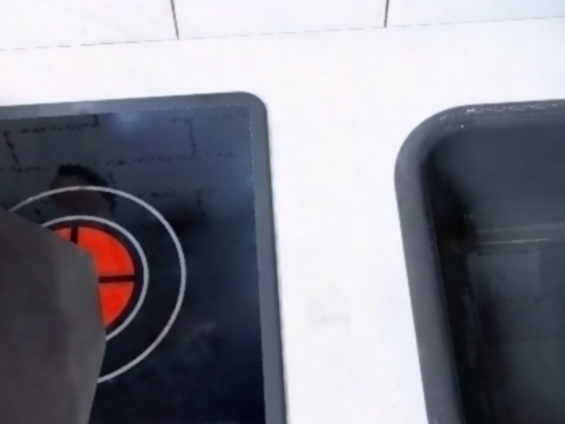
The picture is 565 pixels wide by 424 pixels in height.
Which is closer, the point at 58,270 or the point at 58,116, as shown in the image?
the point at 58,270

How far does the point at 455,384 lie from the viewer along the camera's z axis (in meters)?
0.39

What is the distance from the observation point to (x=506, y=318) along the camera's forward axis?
468 millimetres

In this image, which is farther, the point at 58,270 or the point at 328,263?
the point at 328,263

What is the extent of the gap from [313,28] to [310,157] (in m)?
0.07

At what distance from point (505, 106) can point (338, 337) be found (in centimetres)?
13.2

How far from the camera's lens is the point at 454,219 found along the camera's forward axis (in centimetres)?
48.5

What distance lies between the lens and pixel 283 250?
0.42 metres

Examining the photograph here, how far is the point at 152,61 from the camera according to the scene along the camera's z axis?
1.555 feet

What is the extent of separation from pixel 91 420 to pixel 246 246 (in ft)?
0.30

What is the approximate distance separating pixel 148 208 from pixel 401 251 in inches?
4.21

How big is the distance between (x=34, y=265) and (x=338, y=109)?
385mm

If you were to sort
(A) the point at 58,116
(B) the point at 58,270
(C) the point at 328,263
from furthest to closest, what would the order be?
(A) the point at 58,116 > (C) the point at 328,263 > (B) the point at 58,270

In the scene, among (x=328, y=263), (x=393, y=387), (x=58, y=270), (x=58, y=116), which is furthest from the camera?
(x=58, y=116)

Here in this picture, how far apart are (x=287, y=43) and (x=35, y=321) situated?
410 mm

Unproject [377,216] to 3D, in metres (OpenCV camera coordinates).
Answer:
(0.040, 0.002, 0.427)

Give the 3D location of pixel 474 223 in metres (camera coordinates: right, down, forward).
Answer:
(0.092, 0.005, 0.489)

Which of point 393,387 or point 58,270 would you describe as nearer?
point 58,270

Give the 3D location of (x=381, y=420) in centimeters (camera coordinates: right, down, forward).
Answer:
(3.7, 7.8, 38.1)

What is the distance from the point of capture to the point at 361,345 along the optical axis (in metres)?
0.40

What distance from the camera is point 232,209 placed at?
0.43 m

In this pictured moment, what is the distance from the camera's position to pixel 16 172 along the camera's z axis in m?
0.44

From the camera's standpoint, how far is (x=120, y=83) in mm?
467
